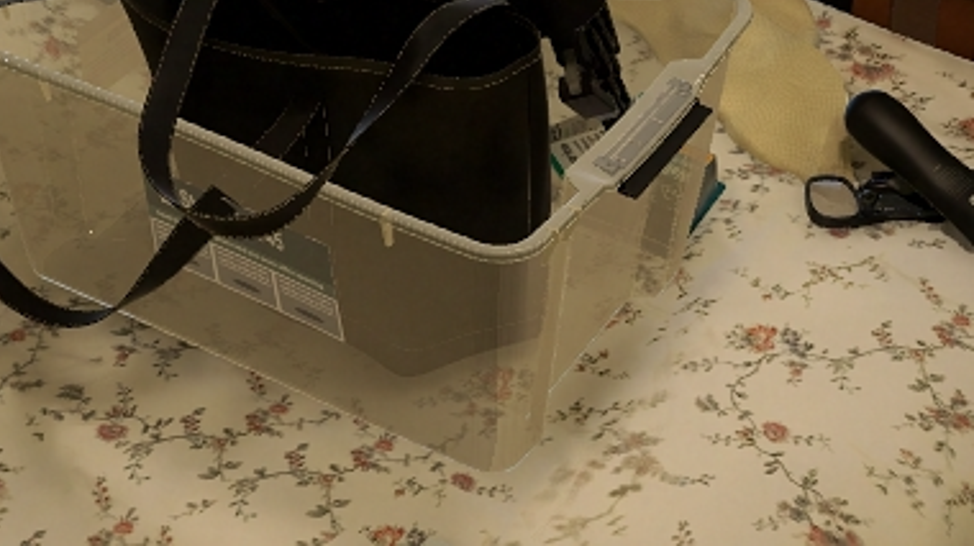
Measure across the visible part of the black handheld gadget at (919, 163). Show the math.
Physical size ≈ 4.2 cm
Endpoints: (904, 179), (939, 143)
Size in pixels = √((939 − 904)² + (179 − 143)²) = 50 px
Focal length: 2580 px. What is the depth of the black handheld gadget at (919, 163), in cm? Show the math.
Distance from the camera = focal length × physical size ÷ size in pixels = 2580 × 4.2 ÷ 50 = 216.7 cm
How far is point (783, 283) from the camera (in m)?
2.111
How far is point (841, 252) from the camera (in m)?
2.136
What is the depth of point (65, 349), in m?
2.085
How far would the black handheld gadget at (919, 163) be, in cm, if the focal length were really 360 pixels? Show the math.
Distance from the camera = focal length × physical size ÷ size in pixels = 360 × 4.2 ÷ 50 = 30.2 cm
